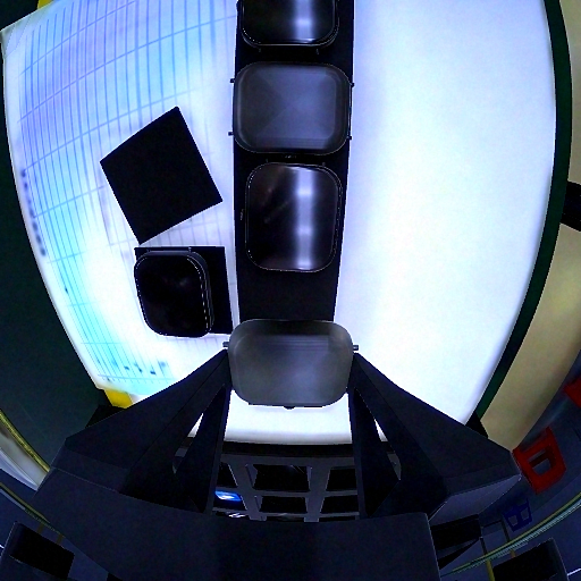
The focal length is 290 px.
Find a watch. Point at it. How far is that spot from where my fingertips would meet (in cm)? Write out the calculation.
Where the fingertips would meet: pixel (290, 363), depth: about 11.5 cm
Watch: pixel (268, 375), depth: about 10.6 cm
Ahead = object depth - fingertip depth = 10.6 - 11.5 = -0.9 cm
Right of the fingertips: about -0.8 cm
Down from the fingertips: about 0.3 cm
Total distance = sqrt(ahead^2 + right^2 + down^2) = sqrt((-0.9)^2 + (-0.8)^2 + 0.3^2) = 1.2 cm
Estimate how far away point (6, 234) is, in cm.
17.1
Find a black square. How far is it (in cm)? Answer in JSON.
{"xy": [175, 176], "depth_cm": 12.2}
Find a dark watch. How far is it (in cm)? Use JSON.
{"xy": [289, 199], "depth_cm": 11.5}
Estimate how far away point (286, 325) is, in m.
0.104
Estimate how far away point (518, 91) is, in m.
0.094
